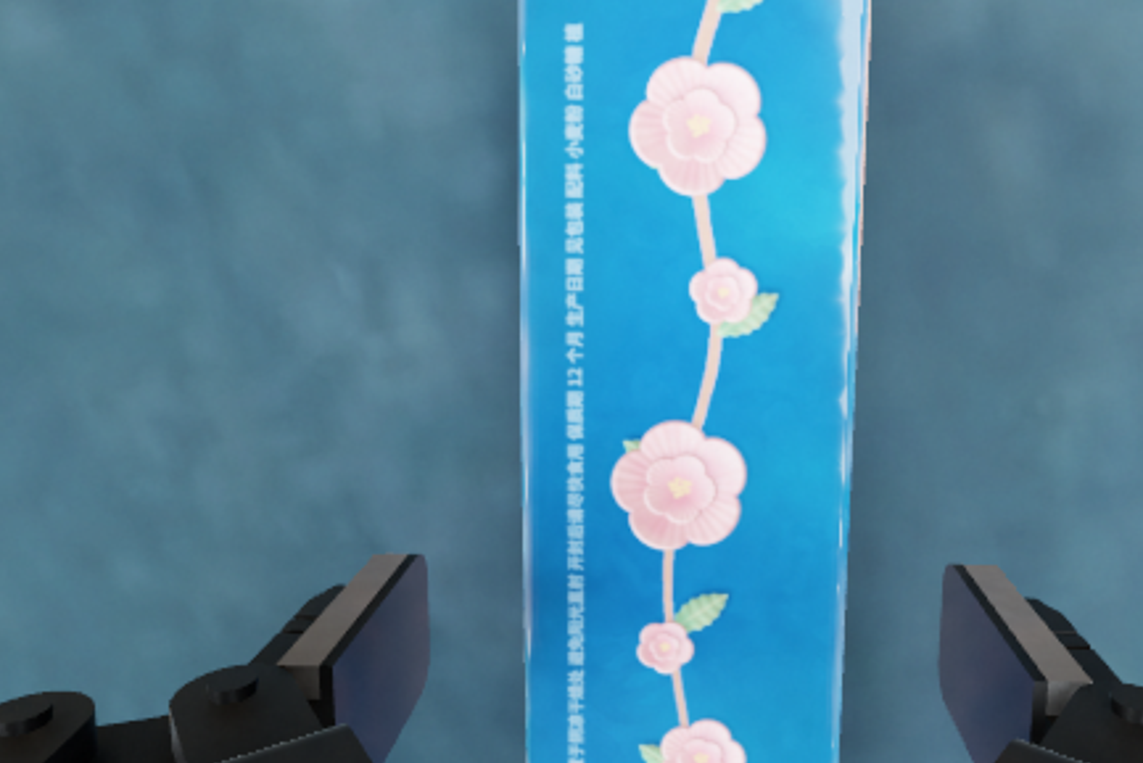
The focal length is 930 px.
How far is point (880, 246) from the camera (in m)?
0.188
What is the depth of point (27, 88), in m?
0.188
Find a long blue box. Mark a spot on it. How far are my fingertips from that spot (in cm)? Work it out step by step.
Where the fingertips would meet: at (683, 607), depth: about 14.7 cm
Long blue box: at (698, 394), depth: about 13.9 cm
Forward = object depth - fingertip depth = 13.9 - 14.7 = -0.8 cm
Right of the fingertips: about 0.2 cm
Down from the fingertips: about -3.4 cm
Straight-line distance = sqrt(forward^2 + right^2 + down^2) = sqrt((-0.8)^2 + 0.2^2 + (-3.4)^2) = 3.5 cm
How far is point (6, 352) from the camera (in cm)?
19.6
